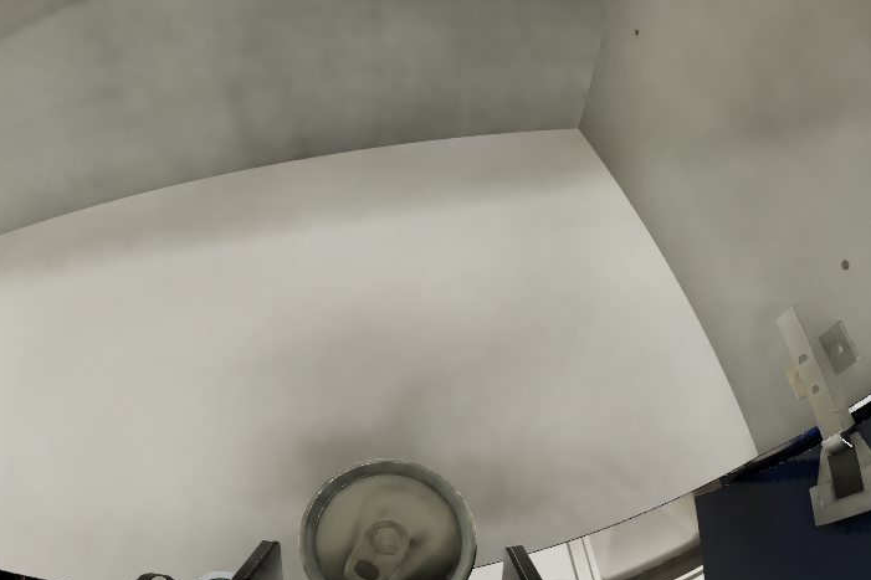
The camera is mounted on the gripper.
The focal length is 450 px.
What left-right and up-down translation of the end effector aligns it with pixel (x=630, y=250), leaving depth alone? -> 176 mm to the right, 154 mm up
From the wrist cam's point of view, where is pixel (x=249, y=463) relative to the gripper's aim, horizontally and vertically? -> 85 mm to the left, 16 mm up
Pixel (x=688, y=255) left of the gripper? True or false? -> false
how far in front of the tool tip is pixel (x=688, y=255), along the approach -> 102 mm
